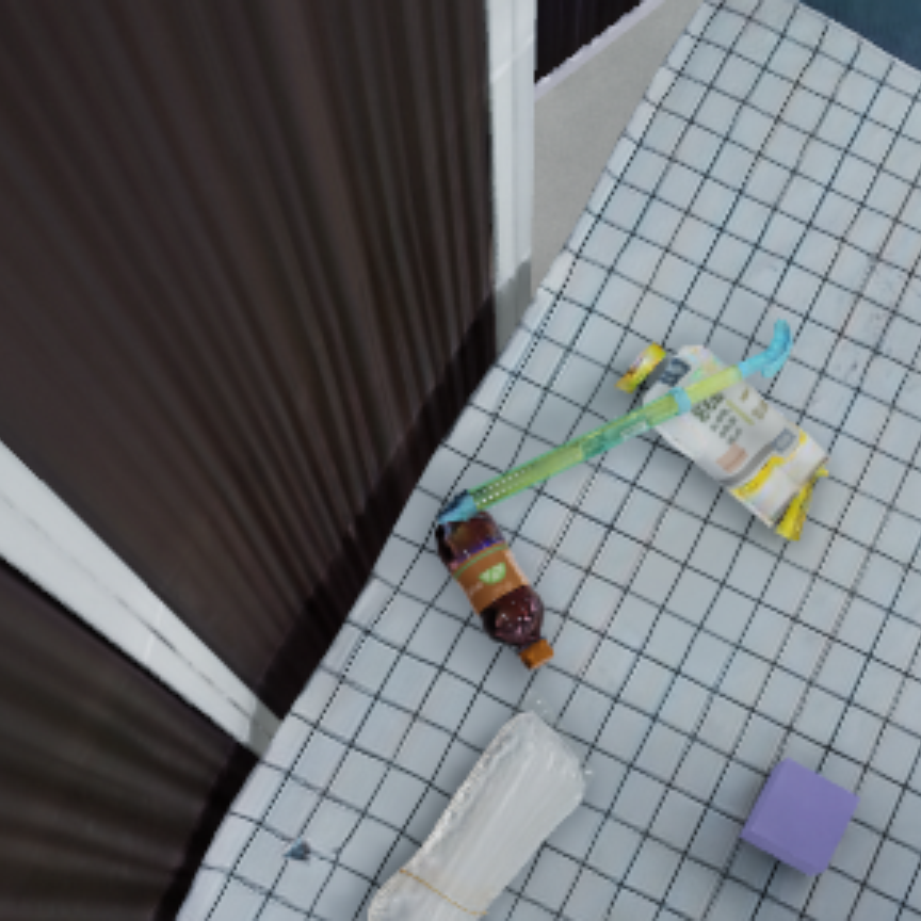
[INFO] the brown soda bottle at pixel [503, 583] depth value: 4.2 feet
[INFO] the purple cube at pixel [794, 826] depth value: 4.0 feet
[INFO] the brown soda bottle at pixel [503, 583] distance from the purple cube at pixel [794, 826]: 1.0 feet
